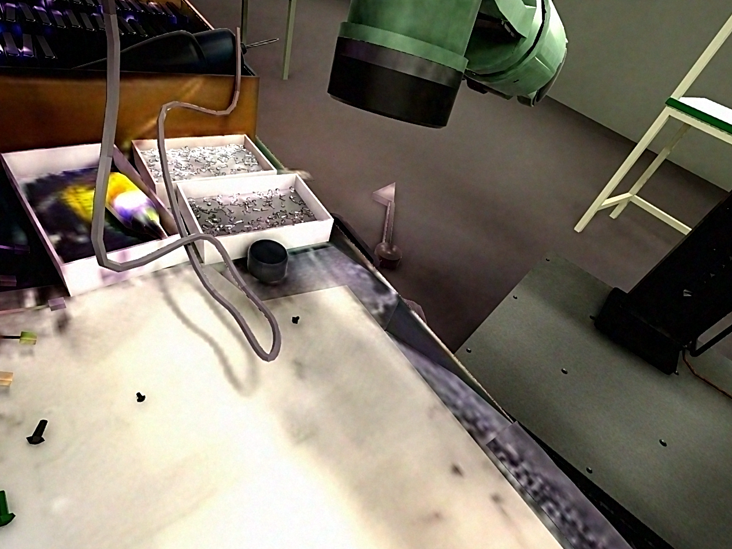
**What's the depth of the glue bottle @ (134, 210) in this frame? [centimeters] Tell me briefly.**
The glue bottle @ (134, 210) is at a depth of 26.9cm.

**Compute the norm of the vector from the bent cord @ (114, 103) to the glue bottle @ (134, 210). [centimeters] Answer in a sentence.**
The glue bottle @ (134, 210) lies at a distance from the bent cord @ (114, 103) of about 14.2cm.

**I'd like to know which is nearer the camera: the small dark round cap @ (271, 264) or the bent cord @ (114, 103). Answer in a sentence.**
Measured from the camera, the closer of the small dark round cap @ (271, 264) and the bent cord @ (114, 103) is the bent cord.

